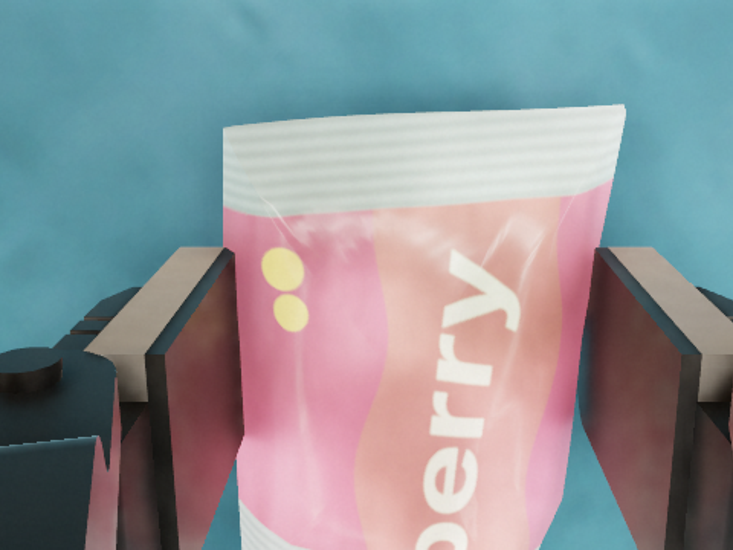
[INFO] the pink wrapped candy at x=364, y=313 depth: 3.8 inches
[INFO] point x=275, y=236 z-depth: 3.8 inches
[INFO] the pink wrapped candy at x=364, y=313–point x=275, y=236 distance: 0.5 inches
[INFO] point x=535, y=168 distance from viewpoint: 3.8 inches
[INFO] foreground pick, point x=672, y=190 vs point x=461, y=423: point x=461, y=423
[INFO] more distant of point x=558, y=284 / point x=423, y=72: point x=423, y=72
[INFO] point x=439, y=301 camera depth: 3.8 inches
